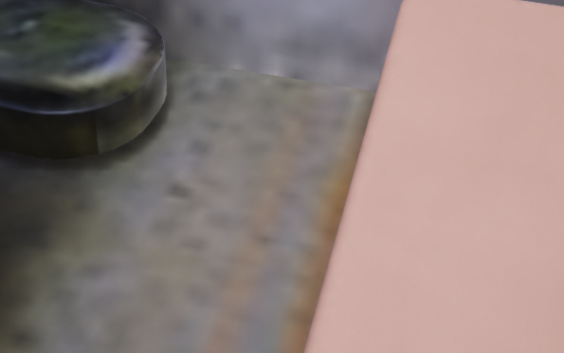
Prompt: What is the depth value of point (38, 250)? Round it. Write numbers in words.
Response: fourteen inches

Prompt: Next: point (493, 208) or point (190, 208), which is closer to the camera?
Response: point (493, 208)

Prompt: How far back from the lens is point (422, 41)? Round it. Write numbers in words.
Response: fourteen inches

